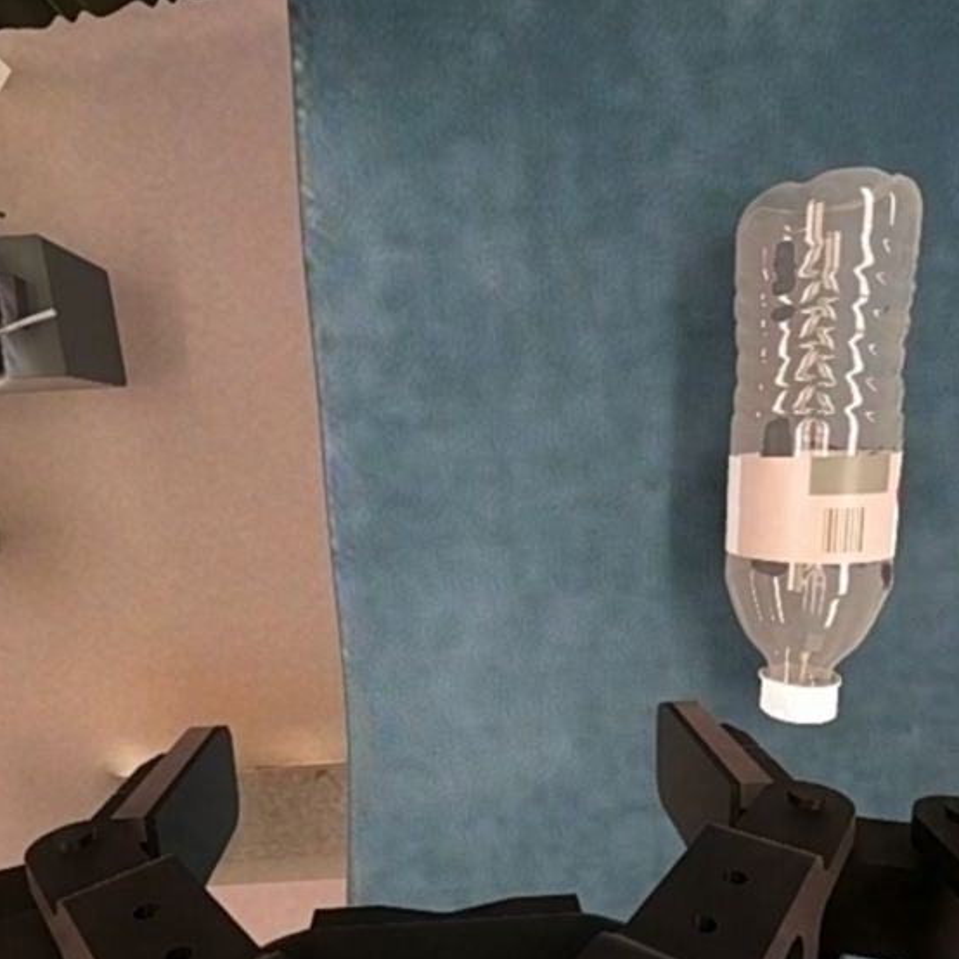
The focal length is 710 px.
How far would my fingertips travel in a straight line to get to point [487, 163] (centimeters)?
26 cm
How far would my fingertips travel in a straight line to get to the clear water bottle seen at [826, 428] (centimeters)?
20 cm
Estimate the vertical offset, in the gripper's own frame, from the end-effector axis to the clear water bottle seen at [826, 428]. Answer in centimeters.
up 7 cm
